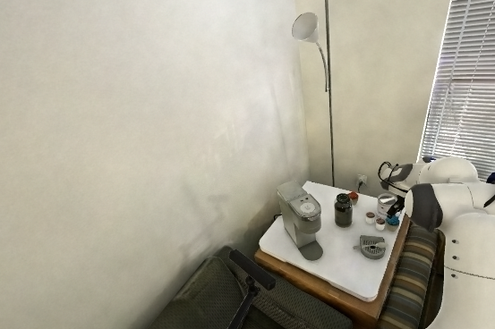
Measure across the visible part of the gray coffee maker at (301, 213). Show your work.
Real span ~ 39.4 cm
Edge pixels: (295, 180), (310, 260)
Span in the image = sqrt((310 - 295)**2 + (260 - 180)**2) = 81 px
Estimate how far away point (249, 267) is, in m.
0.718
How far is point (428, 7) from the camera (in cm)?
115.7
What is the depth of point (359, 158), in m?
1.822
